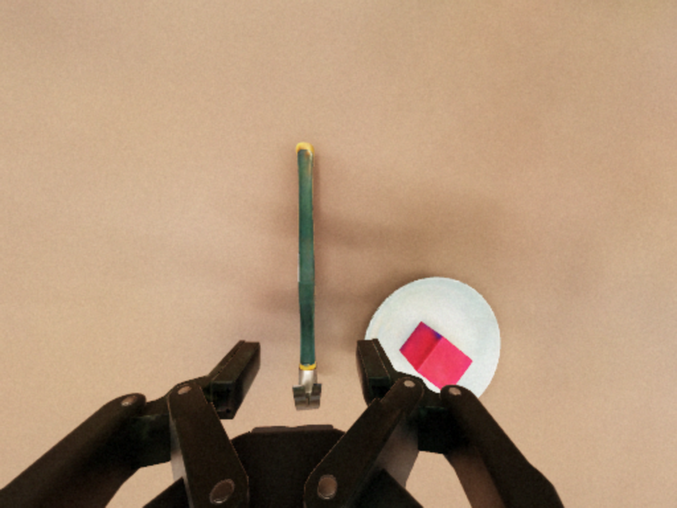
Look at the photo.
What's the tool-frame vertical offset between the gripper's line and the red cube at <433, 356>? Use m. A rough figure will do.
Moving 0.05m down aligns it.
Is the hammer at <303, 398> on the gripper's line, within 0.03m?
No
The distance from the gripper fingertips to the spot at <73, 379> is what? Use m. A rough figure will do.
That's about 0.30m.
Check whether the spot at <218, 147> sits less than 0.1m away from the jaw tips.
No
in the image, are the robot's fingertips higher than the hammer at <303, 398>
Yes.
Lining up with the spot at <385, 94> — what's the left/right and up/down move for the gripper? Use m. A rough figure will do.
Move 0.09m to the right and 0.26m up.
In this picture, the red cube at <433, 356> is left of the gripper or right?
From what I can see, right.
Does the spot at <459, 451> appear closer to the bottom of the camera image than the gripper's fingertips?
Yes.
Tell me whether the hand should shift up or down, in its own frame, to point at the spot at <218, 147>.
You'd move up.
